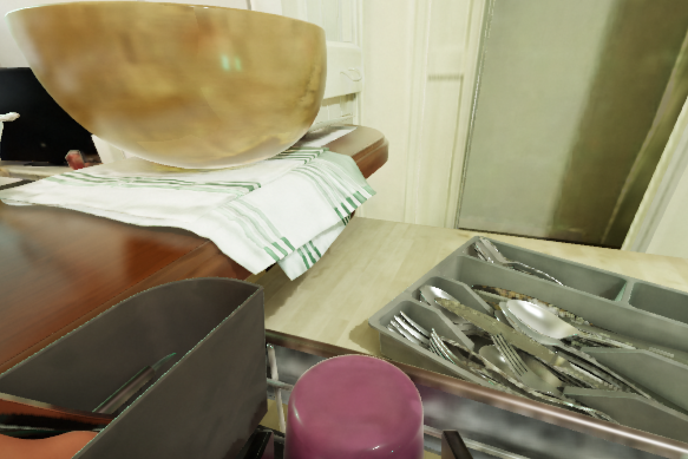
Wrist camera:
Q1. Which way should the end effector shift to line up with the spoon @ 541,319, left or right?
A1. Hmm, right.

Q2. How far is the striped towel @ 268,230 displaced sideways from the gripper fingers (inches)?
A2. About 2.7in to the left, I think.

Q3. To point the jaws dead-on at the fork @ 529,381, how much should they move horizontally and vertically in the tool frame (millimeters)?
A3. It's 153mm to the right and 31mm down.

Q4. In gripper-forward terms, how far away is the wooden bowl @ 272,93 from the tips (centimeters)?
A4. Around 15.8cm forward.

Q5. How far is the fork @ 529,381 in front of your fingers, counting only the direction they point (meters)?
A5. 0.132m forward.

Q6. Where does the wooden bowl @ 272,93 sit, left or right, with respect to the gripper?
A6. Left, no doubt.

